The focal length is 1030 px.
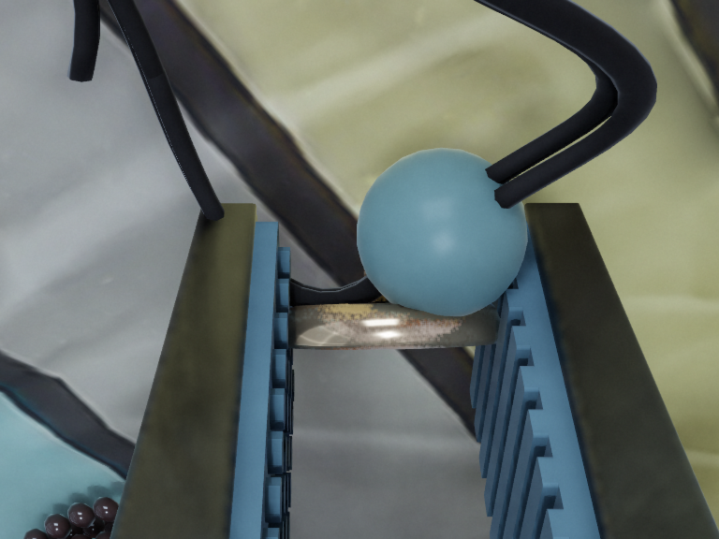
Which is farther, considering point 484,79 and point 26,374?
point 26,374

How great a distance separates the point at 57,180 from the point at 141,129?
1.3 cm

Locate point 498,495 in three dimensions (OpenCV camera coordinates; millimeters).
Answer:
(12, 19, 87)

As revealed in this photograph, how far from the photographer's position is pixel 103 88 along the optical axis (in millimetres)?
120

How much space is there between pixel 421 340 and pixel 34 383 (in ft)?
0.290

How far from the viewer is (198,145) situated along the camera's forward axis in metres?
0.124

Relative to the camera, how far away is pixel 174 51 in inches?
4.56

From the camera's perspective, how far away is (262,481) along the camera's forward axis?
0.069 m

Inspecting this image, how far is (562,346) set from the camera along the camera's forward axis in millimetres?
78

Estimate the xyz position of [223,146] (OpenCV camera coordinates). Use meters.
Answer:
(-0.016, -0.015, 0.124)

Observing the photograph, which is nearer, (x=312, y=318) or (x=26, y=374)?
(x=312, y=318)

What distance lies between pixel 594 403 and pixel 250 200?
0.066 metres

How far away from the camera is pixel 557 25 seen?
56 mm

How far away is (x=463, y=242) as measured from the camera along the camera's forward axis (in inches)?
3.09

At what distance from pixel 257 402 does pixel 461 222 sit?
20mm

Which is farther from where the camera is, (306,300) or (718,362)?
(718,362)

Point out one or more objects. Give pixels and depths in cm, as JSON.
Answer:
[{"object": "black cord hair tie", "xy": [439, 222], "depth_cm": 7.8}]

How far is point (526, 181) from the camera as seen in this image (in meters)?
0.078
